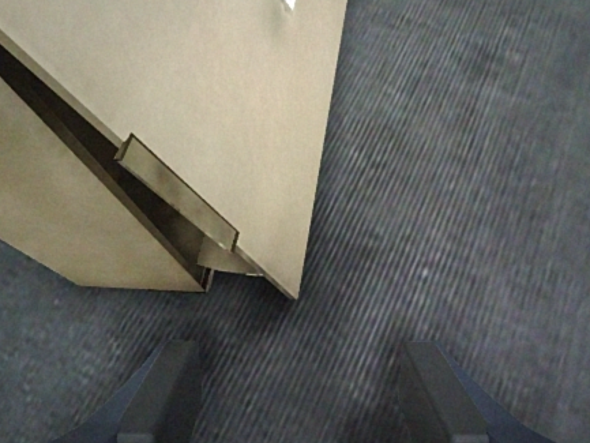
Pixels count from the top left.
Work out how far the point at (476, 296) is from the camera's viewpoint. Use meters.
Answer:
Depth: 0.165 m.
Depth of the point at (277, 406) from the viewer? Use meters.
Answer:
I'd estimate 0.148 m.
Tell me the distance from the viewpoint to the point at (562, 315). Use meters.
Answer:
About 0.161 m from the camera.
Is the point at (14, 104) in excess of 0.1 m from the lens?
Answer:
no
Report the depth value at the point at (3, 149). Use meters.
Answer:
About 0.081 m.
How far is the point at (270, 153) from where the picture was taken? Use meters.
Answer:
Roughly 0.132 m from the viewpoint.
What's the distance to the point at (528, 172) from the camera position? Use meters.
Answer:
The camera is 0.189 m from the point at (528, 172).
